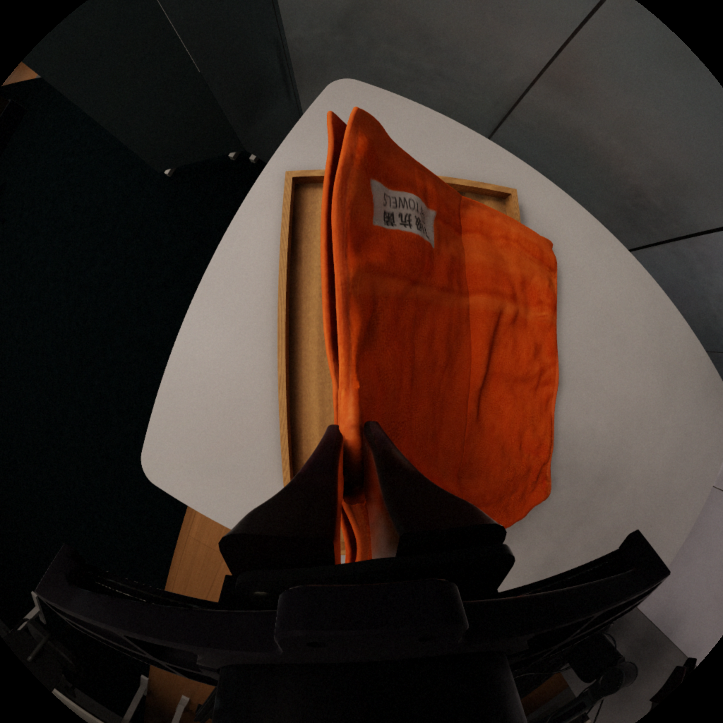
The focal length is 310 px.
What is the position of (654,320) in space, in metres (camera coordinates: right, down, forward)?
(0.469, -0.065, 0.342)

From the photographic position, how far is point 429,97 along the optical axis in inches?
15.04

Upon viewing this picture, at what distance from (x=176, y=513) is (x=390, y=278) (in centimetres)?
143.6

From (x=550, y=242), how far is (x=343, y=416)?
1.127 feet

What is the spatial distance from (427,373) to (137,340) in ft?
4.101

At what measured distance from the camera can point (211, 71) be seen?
1.589 feet

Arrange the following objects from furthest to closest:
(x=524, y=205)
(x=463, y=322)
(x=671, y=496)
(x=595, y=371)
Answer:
1. (x=671, y=496)
2. (x=595, y=371)
3. (x=524, y=205)
4. (x=463, y=322)

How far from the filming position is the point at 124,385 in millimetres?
1038

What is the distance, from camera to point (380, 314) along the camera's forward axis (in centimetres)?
15.5

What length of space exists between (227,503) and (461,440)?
0.930 ft

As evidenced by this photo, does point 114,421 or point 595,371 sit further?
point 114,421

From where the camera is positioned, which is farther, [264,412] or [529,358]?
[264,412]

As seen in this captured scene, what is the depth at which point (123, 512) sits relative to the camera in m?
1.083

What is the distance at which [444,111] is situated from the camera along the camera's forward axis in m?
0.404

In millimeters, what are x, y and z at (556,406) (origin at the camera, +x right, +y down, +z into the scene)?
(249, 57, 343)

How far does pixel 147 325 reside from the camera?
102.4 cm

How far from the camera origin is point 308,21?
0.844 ft
